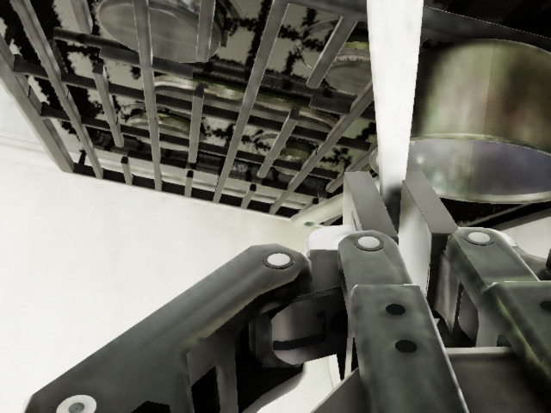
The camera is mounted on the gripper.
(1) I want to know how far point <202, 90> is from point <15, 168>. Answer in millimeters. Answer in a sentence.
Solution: That's roughly 677 mm.
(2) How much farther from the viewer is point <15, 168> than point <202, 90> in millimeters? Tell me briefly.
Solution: Around 539 mm deeper.
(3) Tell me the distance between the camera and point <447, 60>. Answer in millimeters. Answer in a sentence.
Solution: The depth is 439 mm.
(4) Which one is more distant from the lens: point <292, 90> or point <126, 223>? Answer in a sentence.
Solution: It would be point <126, 223>.
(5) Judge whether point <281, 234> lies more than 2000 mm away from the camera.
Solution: No
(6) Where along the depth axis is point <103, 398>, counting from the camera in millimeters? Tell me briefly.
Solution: 86 mm from the camera.
